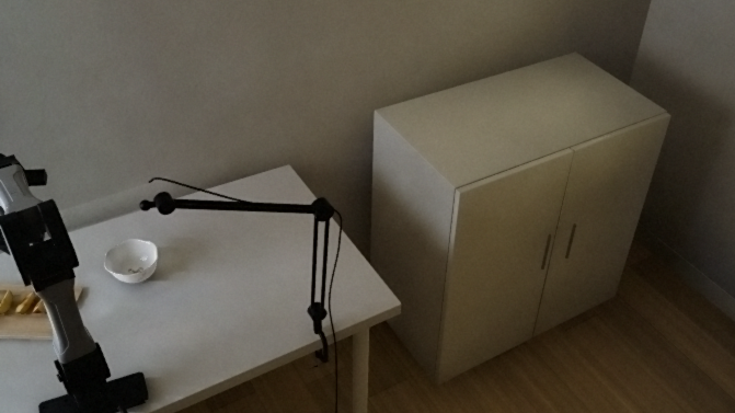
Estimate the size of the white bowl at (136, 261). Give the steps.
Actual size ≈ 11.4 cm
Opposite edges: (105, 260), (156, 260)
Size in pixels = 156 − 105 = 51 px
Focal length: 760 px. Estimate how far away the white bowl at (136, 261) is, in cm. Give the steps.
Depth = focal length × actual size / size in pixels = 760 × 11.4 / 51 = 169.9 cm
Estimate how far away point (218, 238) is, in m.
1.933
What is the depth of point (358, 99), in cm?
220.9
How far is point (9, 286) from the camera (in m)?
1.750
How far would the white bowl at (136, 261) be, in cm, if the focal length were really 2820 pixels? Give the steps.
Depth = focal length × actual size / size in pixels = 2820 × 11.4 / 51 = 630.4 cm
